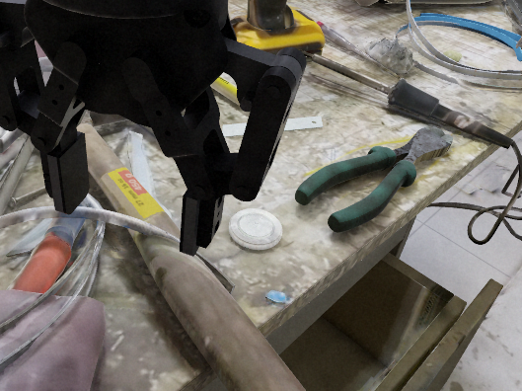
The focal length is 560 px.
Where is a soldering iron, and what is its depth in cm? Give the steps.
Position in the image: (410, 96)
Edge pixels: (401, 107), (410, 84)
Span in the image = sqrt((410 - 401)**2 + (107 - 84)**2) = 25 px
True span ~ 2.4 cm
Distance = focal length * true span / span in the image = 560 * 2.4 / 25 = 53.8 cm
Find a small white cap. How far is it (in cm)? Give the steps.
Position in the image: (255, 236)
Edge pixels: (229, 229), (282, 229)
Span in the image = 282 - 229 = 53 px
True span ~ 3.9 cm
Distance = focal length * true span / span in the image = 560 * 3.9 / 53 = 41.2 cm
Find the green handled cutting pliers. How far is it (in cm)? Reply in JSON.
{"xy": [410, 152], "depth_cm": 48.1}
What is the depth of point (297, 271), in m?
0.38
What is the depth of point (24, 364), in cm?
28.3
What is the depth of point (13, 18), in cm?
22.6
